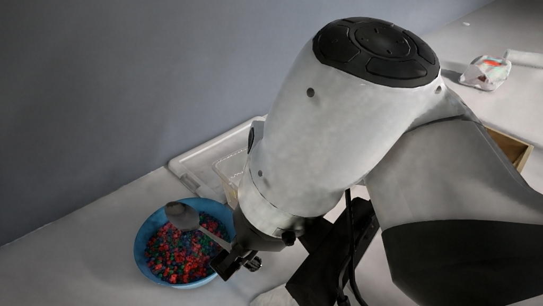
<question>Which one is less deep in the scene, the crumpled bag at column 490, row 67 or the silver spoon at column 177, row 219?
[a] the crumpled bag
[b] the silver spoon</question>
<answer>[b] the silver spoon</answer>
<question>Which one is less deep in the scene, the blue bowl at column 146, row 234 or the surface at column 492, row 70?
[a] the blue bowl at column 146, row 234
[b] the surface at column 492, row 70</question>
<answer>[a] the blue bowl at column 146, row 234</answer>
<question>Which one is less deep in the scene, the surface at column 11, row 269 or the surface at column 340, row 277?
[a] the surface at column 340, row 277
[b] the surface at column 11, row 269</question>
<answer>[a] the surface at column 340, row 277</answer>
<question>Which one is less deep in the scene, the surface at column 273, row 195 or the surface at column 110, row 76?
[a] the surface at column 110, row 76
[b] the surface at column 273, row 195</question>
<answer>[b] the surface at column 273, row 195</answer>
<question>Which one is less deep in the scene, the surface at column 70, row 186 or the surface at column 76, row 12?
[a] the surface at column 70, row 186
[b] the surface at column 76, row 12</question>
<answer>[b] the surface at column 76, row 12</answer>
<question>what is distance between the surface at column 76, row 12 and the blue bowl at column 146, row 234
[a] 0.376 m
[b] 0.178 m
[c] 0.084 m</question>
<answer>[a] 0.376 m</answer>
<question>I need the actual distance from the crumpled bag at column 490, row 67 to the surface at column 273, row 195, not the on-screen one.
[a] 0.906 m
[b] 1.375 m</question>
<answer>[b] 1.375 m</answer>
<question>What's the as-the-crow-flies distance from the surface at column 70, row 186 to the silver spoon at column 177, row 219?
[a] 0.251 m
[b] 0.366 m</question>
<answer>[a] 0.251 m</answer>
